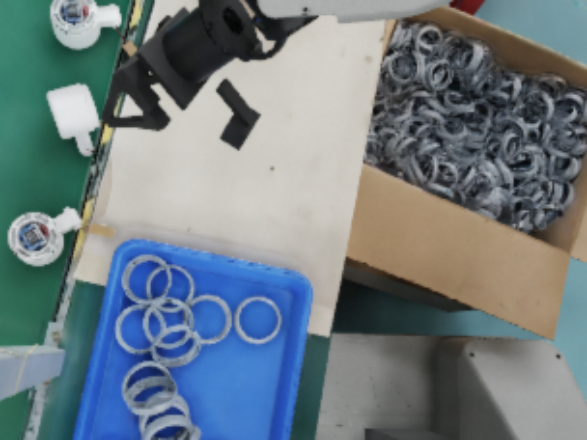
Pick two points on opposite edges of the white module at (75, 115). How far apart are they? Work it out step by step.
True size ≈ 8.5 cm
Edge pixels: (66, 87), (89, 156)
Size in the image = √((89 − 66)² + (156 − 87)²) = 73 px
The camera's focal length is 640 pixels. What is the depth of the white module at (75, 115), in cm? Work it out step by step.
Distance = focal length × true size / size in the image = 640 × 8.5 / 73 = 74.5 cm
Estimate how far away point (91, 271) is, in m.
0.78
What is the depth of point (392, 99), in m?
1.33
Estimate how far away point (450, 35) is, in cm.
130.0
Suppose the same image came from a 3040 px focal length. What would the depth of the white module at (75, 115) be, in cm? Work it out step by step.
Distance = focal length × true size / size in the image = 3040 × 8.5 / 73 = 354.0 cm
